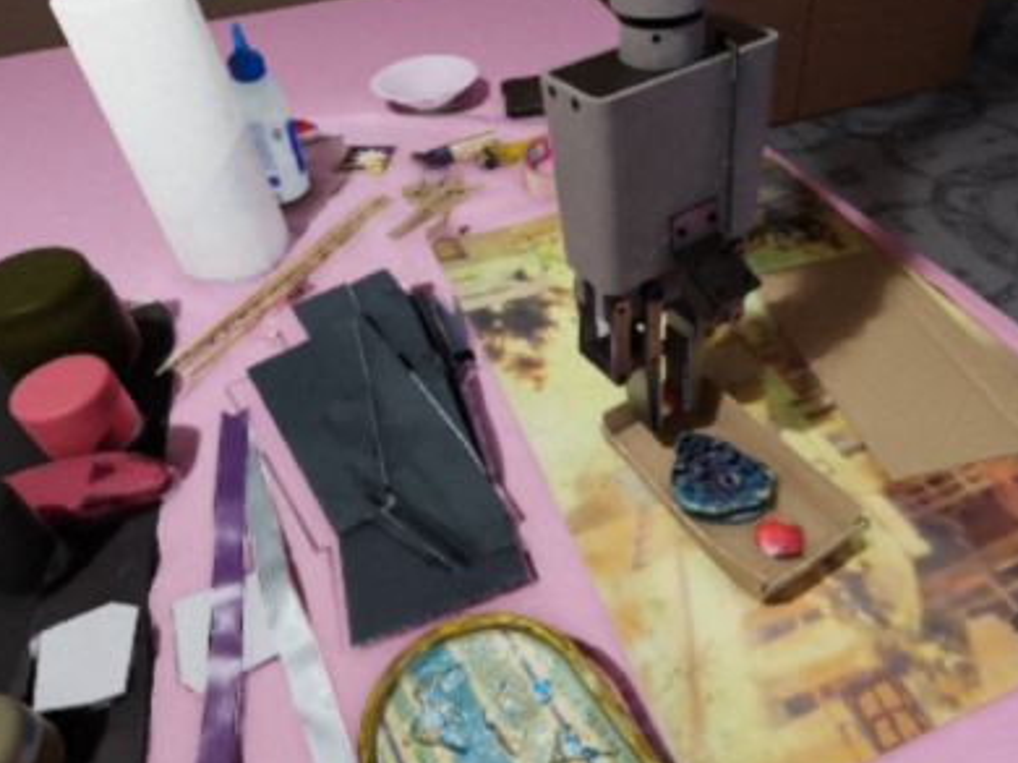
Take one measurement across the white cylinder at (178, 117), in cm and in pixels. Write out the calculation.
Physical size ≈ 8.7 cm
Endpoints: (122, 146), (232, 91)
Size in the image = √((232 − 122)² + (146 − 91)²) = 123 px
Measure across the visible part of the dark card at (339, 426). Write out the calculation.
Physical size ≈ 5.7 cm
Endpoints: (290, 453), (373, 408)
Size in the image = √((373 − 290)² + (453 − 408)²) = 94 px
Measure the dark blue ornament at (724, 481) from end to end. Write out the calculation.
Physical size ≈ 5.6 cm
Endpoints: (671, 471), (772, 491)
Size in the image = √((772 − 671)² + (491 − 471)²) = 103 px
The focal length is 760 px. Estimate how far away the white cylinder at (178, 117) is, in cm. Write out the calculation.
Distance = focal length × physical size / size in the image = 760 × 8.7 / 123 = 53.8 cm
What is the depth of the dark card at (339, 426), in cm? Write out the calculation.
Distance = focal length × physical size / size in the image = 760 × 5.7 / 94 = 46.1 cm
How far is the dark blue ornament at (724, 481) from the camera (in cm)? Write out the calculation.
Distance = focal length × physical size / size in the image = 760 × 5.6 / 103 = 41.3 cm
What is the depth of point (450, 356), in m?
0.516
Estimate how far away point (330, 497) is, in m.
0.443
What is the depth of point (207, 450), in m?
0.495
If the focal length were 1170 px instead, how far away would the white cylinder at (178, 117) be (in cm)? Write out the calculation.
Distance = focal length × physical size / size in the image = 1170 × 8.7 / 123 = 82.8 cm
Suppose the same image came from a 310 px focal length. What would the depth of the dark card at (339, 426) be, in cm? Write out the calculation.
Distance = focal length × physical size / size in the image = 310 × 5.7 / 94 = 18.8 cm
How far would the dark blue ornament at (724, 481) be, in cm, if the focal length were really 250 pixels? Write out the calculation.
Distance = focal length × physical size / size in the image = 250 × 5.6 / 103 = 13.6 cm
